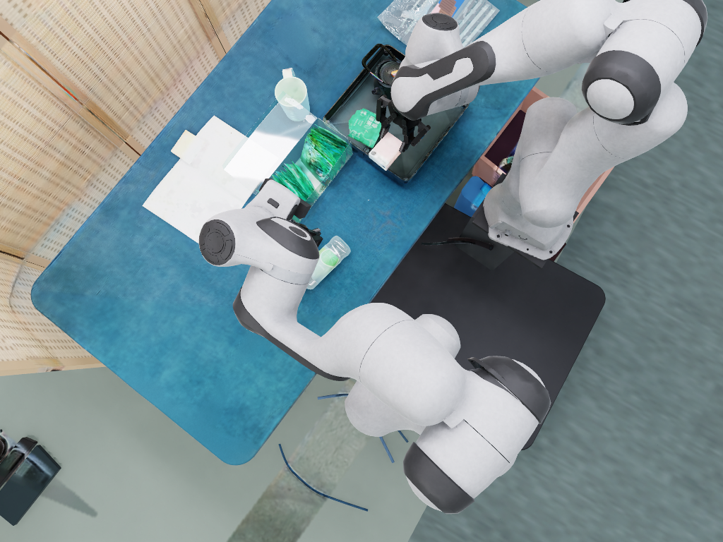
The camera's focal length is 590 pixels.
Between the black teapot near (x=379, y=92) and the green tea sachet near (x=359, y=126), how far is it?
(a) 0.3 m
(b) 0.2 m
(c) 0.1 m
c

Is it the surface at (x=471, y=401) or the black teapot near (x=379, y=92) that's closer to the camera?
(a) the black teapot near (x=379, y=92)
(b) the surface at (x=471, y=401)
b

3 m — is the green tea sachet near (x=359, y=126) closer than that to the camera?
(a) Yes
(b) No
a

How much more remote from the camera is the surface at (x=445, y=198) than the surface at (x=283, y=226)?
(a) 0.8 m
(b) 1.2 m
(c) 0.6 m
c

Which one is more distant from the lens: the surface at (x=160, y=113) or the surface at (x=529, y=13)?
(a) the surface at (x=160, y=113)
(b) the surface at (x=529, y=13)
a

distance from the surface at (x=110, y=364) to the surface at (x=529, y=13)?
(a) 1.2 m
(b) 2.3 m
a

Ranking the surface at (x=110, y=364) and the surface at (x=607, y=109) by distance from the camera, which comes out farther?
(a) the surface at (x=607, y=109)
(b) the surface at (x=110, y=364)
b

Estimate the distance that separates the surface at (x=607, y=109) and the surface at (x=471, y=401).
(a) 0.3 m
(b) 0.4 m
b

